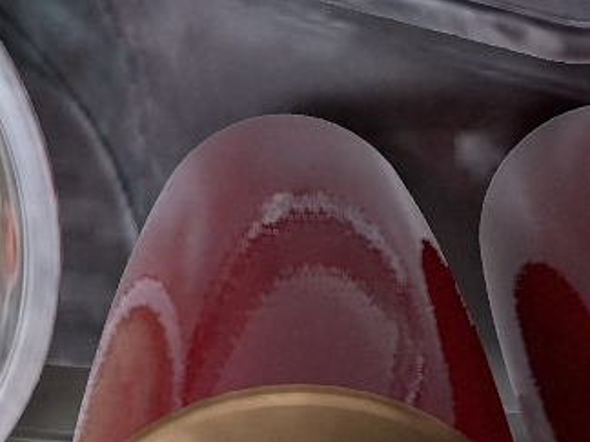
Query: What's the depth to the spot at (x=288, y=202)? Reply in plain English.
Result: The spot at (x=288, y=202) sits about 260 millimetres away.
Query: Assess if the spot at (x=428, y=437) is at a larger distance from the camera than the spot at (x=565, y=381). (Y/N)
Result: N.
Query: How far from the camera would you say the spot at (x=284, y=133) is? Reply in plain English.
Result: Approximately 314 millimetres.
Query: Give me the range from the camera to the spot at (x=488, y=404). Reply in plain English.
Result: Looks like 216 millimetres.
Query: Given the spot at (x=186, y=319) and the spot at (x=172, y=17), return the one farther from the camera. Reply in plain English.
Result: The spot at (x=172, y=17) is the farther one.
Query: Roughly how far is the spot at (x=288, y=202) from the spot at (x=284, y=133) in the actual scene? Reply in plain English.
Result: Best guess: 57 millimetres.
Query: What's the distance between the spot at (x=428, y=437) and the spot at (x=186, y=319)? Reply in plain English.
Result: I'd say 50 millimetres.
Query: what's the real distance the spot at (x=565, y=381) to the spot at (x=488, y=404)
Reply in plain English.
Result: That's roughly 41 millimetres.
